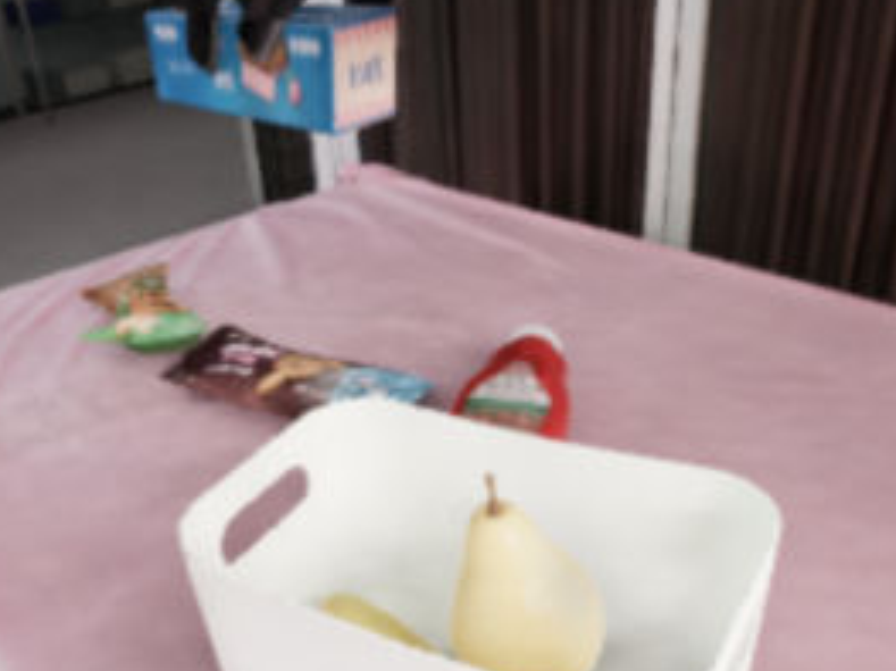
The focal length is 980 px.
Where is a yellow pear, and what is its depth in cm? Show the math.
Pixel: (502, 611)
Edges: (460, 563), (602, 610)
Apparent size = √((602 − 460)² + (610 − 563)²) = 150 px
Actual size ≈ 7.0 cm
Distance from the camera = focal length × actual size ÷ apparent size = 980 × 7.0 ÷ 150 = 45.7 cm
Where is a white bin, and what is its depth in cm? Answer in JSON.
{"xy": [683, 642], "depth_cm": 47.5}
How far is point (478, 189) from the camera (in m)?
1.31
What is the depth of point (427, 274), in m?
0.97
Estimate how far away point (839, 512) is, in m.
0.57
